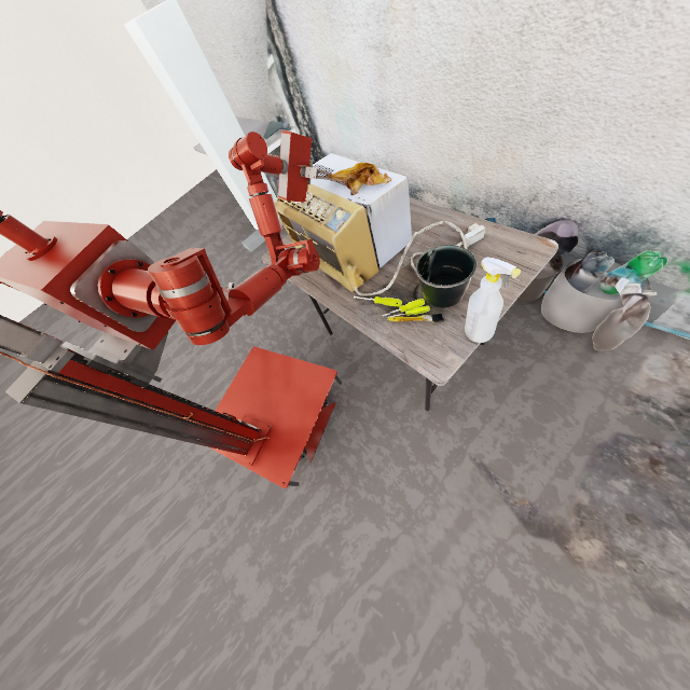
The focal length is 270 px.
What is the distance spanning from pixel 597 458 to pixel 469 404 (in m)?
0.512

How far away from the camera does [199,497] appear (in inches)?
58.34

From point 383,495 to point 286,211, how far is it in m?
1.289

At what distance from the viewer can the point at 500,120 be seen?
1.182 metres

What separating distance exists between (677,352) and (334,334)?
1.665m

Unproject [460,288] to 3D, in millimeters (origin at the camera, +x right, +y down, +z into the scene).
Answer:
(334, -163, 765)

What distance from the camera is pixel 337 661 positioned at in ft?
3.370

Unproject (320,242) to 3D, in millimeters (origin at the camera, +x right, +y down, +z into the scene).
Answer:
(-89, -377, 971)

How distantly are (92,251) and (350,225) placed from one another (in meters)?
0.611

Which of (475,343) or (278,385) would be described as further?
(278,385)

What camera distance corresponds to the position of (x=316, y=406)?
125.8 cm

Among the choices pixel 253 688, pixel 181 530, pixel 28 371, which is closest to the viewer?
pixel 28 371

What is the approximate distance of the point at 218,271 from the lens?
2.470 m

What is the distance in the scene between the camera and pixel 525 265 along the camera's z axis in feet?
2.802

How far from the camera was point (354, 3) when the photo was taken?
1269 mm

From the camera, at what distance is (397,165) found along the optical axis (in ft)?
5.735

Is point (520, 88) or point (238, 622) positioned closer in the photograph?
point (520, 88)
